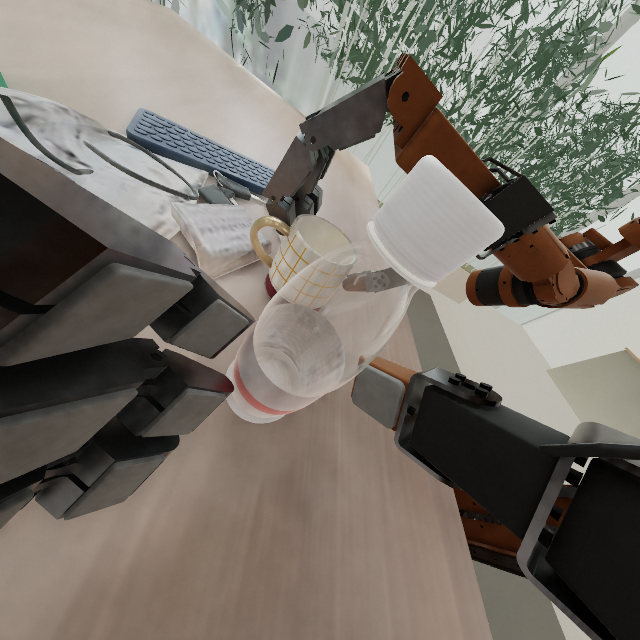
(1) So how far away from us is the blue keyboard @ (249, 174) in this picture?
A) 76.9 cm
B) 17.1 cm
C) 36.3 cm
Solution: C
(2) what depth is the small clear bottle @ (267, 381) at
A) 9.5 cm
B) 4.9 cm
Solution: A
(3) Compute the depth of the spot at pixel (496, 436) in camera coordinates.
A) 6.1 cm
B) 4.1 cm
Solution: A
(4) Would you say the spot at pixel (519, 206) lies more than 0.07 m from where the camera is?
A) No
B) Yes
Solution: B
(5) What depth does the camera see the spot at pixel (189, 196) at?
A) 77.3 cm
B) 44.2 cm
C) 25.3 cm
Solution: C
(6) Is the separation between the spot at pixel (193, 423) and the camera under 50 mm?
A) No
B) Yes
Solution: A
